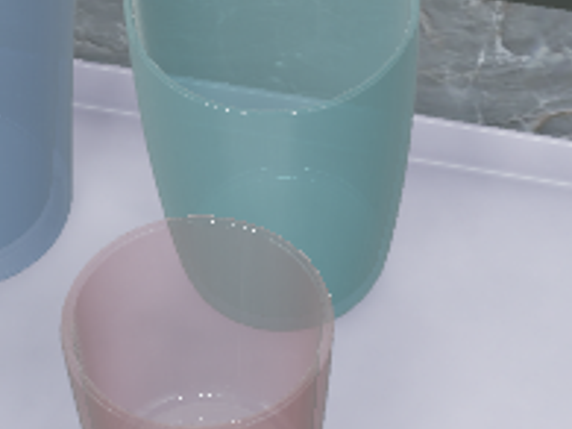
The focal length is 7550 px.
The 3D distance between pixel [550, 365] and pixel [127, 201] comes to 0.4 feet.
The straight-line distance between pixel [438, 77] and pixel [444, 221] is 0.2 feet.
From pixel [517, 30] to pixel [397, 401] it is 0.5 feet.
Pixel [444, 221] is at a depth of 7.1 feet.
